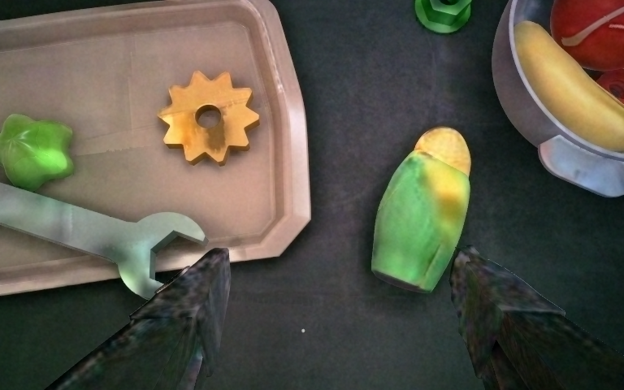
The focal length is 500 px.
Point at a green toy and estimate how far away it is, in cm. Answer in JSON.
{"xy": [21, 135], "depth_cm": 24.4}
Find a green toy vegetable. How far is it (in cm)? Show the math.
Position in the image: (409, 209)
Edges: (397, 286), (450, 127)
Size in pixels = sqrt((450 - 397)^2 + (286 - 127)^2) = 168 px
Real size ≈ 8.3 cm
Depth = focal length * real size / size in pixels = 500 * 8.3 / 168 = 24.7 cm
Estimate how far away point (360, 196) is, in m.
0.272
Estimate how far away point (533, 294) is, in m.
0.103
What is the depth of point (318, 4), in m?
0.297
